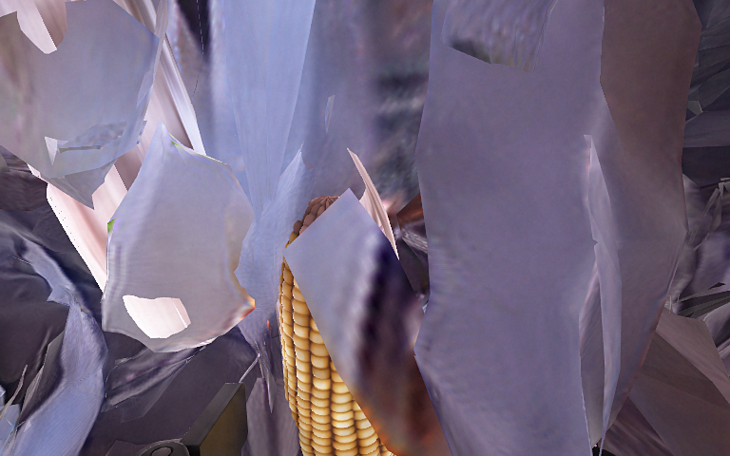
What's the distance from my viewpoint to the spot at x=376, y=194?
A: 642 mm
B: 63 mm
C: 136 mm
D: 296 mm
C
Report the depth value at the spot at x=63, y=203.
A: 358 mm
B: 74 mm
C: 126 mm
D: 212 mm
C
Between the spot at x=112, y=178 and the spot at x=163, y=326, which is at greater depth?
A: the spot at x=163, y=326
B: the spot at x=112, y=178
A
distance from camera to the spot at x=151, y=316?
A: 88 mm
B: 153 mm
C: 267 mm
B
